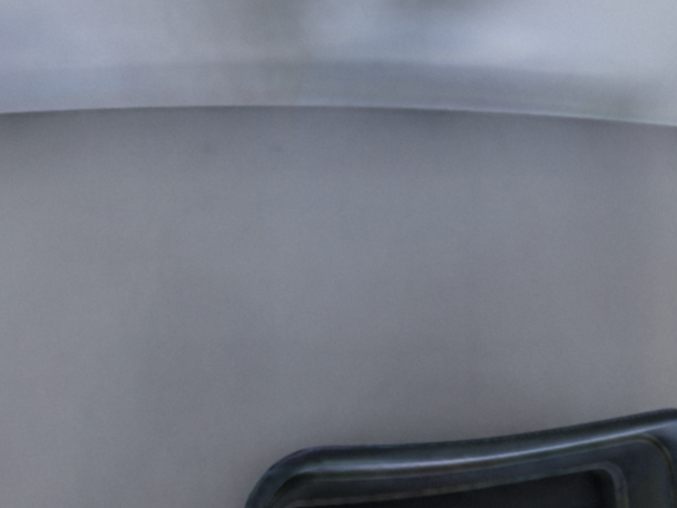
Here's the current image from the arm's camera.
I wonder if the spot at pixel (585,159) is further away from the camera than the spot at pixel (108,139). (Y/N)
Y

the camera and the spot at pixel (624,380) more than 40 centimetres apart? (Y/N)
N

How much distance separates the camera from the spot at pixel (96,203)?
24.7 centimetres

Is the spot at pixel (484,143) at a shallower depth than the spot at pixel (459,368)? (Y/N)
N

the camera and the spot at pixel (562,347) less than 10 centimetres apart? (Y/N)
N

